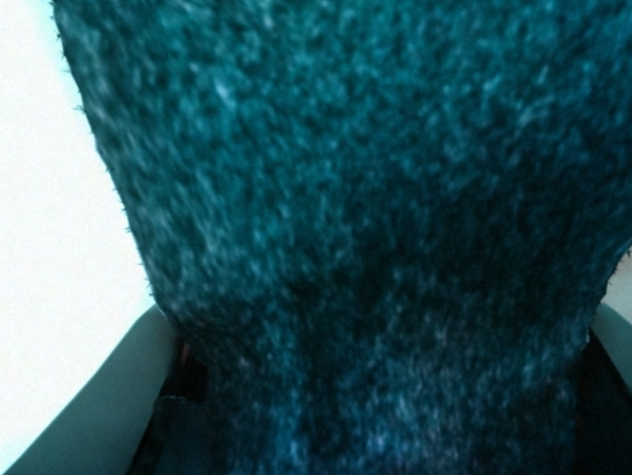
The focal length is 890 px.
Depth to the spot at column 166, row 265, please.
7.3 centimetres

Let me know the depth of the spot at column 368, row 125.
6.4 centimetres

At what distance from the camera does the spot at column 527, row 441 appear?
7.7 centimetres

